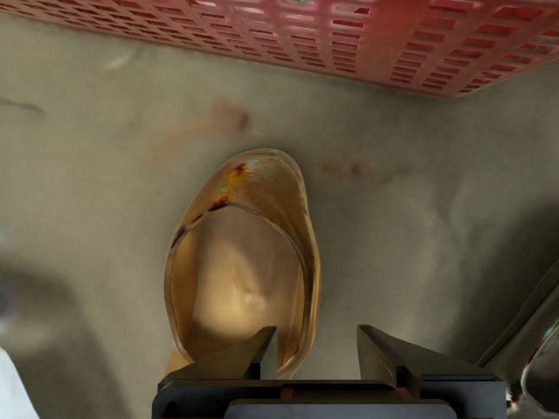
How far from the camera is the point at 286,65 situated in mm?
260

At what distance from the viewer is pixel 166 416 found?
0.101m

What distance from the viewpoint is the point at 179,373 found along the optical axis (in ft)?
0.376

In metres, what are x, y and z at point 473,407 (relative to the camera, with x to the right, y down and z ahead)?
(0.049, 0.050, 0.102)

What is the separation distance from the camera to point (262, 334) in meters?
0.161

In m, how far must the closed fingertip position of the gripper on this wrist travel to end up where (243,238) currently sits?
0.105

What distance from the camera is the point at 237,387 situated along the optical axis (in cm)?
9.9

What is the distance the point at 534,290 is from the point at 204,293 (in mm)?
214

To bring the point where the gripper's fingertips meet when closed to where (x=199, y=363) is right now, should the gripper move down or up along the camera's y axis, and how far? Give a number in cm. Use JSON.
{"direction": "up", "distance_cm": 1.9}

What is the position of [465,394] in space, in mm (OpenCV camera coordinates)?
(48, 47, 102)

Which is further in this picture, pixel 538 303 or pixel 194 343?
pixel 194 343

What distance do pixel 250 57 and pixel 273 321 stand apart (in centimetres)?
17.1

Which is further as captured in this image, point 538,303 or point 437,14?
point 538,303

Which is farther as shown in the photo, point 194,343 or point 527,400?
point 194,343

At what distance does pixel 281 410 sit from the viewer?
0.287 ft

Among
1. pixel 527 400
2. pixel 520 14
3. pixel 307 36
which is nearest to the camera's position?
pixel 307 36

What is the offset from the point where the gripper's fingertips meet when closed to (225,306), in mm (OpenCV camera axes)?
(-54, 1, 95)

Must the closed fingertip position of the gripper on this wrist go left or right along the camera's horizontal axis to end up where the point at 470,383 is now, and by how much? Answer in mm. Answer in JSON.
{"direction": "right", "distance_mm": 31}

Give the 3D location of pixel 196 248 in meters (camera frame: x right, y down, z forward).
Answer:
(-0.054, 0.025, 0.269)

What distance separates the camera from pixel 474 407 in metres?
0.102

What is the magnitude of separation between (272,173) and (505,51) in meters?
0.128

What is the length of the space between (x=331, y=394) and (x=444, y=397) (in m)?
0.030

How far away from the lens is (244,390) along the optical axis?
0.325 feet

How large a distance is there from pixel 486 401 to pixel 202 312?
0.688 ft

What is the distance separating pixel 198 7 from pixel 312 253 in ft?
0.418

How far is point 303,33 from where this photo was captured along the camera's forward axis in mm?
179

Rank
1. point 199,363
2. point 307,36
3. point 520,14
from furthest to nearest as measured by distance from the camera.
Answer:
point 520,14 → point 307,36 → point 199,363
